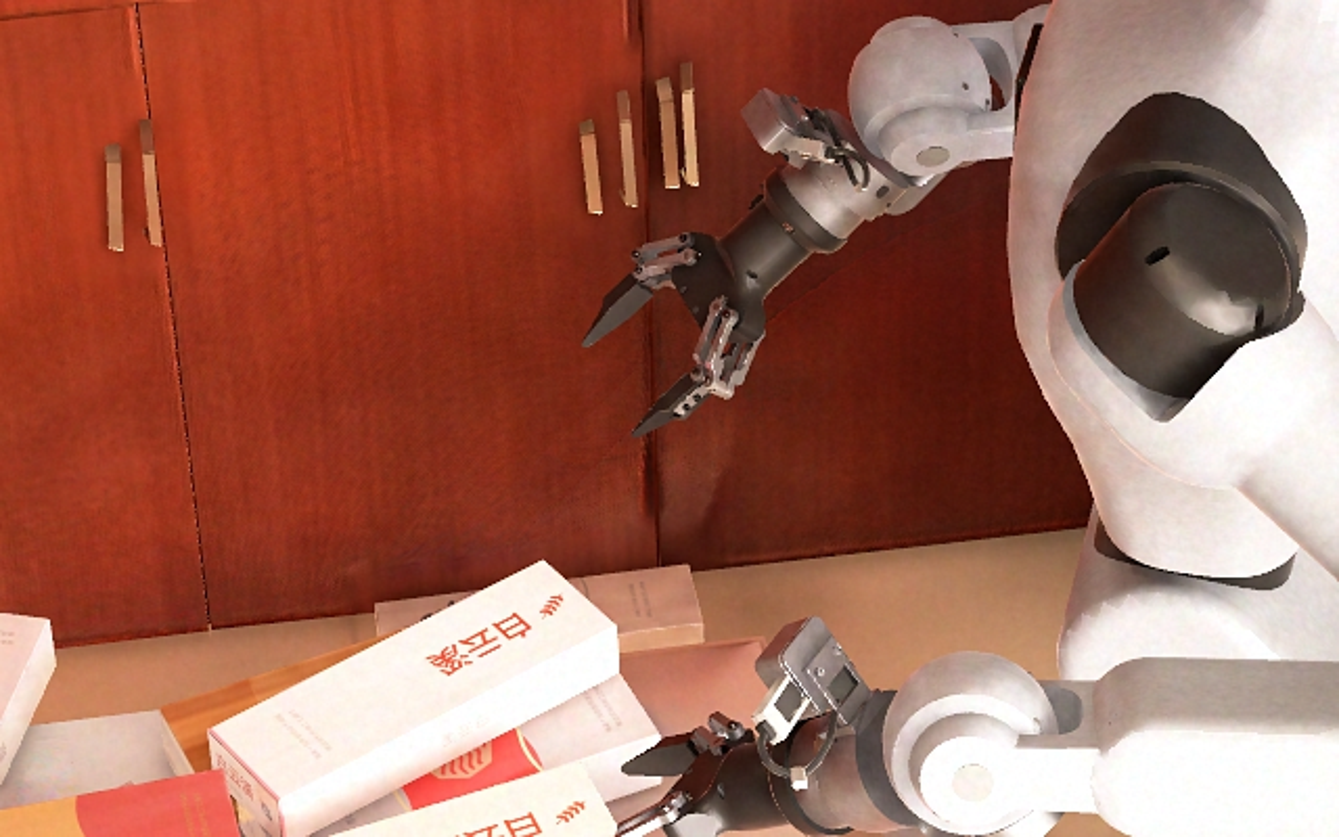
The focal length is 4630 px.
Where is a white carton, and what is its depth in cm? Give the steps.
Location: (375, 693)
Edge pixels: (385, 640), (447, 763)
Size in pixels = sqrt((447 - 385)^2 + (763 - 640)^2) = 138 px
Physical size: about 10.0 cm
Distance = focal length * physical size / size in pixels = 4630 * 10.0 / 138 = 335.5 cm
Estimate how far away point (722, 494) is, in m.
4.036
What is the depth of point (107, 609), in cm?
401.1
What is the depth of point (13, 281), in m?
3.771
